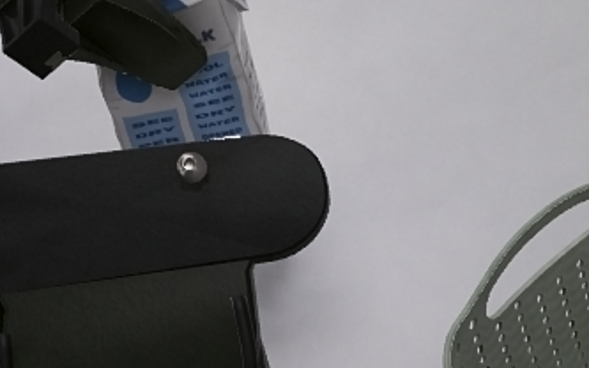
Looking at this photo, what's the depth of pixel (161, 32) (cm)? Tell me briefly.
I'd say 52.1 cm.
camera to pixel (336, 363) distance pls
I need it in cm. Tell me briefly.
57.5 cm or so.
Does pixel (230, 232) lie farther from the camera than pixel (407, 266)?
No.
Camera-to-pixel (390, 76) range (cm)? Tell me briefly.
About 70.4 cm.
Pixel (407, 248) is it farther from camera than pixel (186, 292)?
Yes.
